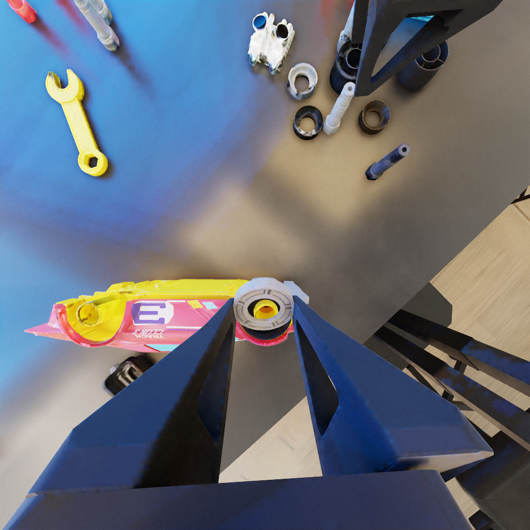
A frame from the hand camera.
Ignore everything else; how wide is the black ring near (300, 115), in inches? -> My estimate is 1.5 inches.
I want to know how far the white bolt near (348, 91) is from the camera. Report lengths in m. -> Estimated at 0.172 metres.
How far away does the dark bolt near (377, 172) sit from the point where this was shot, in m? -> About 0.213 metres.
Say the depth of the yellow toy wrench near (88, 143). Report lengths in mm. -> 219 millimetres, roughly.
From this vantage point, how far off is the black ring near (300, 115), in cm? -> It's about 22.0 centimetres away.
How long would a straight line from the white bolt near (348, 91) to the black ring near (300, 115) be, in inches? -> Roughly 2.6 inches.
